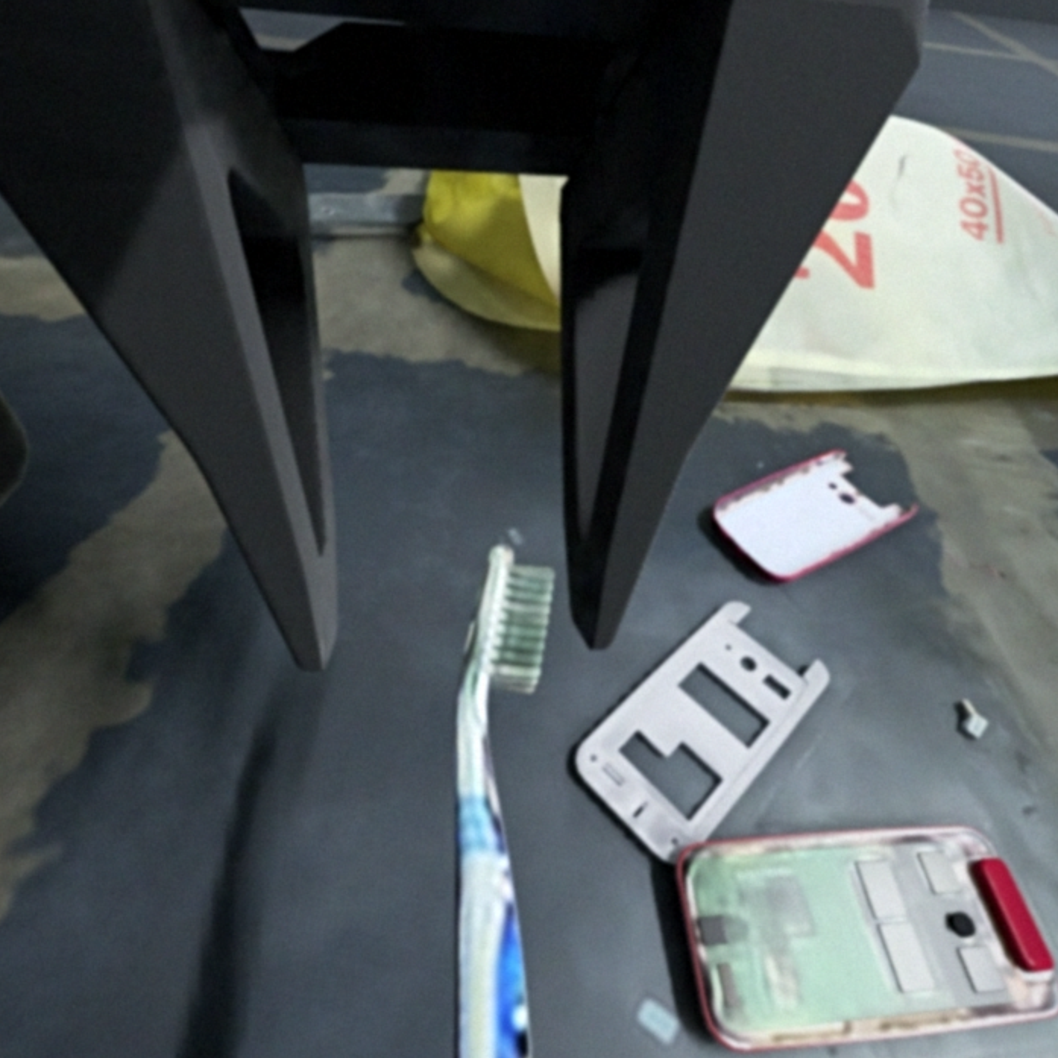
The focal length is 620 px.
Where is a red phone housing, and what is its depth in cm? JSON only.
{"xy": [811, 919], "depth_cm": 18.8}
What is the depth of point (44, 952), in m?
0.17
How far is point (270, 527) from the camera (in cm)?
7.0
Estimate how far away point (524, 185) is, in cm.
34.1
